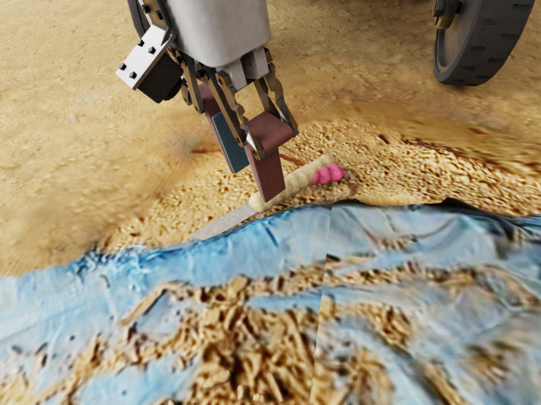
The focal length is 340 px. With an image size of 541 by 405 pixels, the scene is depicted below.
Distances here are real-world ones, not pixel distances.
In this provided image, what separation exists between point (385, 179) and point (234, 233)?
0.534ft

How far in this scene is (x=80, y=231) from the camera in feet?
0.957

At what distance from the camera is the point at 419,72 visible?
46.2 centimetres

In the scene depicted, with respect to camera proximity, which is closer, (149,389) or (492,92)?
(149,389)

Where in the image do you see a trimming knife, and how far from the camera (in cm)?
[326,172], 32.0 cm

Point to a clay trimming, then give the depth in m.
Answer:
[222, 375], 0.212 m

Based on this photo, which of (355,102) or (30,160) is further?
(355,102)

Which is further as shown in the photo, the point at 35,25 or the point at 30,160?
the point at 35,25

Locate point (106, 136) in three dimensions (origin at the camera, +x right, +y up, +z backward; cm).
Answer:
(-18.6, 7.5, -38.1)

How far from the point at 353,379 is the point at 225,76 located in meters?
0.190

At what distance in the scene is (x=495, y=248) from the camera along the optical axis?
0.783ft

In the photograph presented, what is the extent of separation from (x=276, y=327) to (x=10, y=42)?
0.680m

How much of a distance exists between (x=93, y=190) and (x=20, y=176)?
82 millimetres

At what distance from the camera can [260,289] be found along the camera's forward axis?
0.848ft

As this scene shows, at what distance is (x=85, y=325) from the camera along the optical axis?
24.1 centimetres

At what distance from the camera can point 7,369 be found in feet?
0.727

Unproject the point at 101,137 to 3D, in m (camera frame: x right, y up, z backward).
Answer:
(-0.192, 0.073, -0.380)

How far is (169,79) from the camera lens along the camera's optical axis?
18.2 cm

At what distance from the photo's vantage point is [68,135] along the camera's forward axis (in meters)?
0.384
